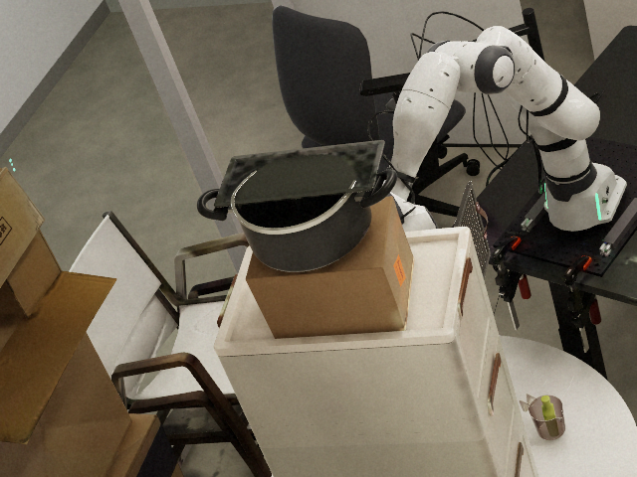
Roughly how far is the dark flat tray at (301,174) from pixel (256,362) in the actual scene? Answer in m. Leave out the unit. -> 0.38
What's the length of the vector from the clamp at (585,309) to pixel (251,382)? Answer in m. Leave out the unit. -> 1.07
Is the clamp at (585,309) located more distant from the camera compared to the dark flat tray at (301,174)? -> yes
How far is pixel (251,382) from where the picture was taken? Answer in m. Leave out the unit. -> 2.63
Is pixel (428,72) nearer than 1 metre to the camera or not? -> no
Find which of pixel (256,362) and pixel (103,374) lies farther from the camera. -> pixel (103,374)
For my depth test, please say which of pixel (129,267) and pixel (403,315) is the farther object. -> pixel (129,267)
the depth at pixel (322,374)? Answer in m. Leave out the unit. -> 2.58
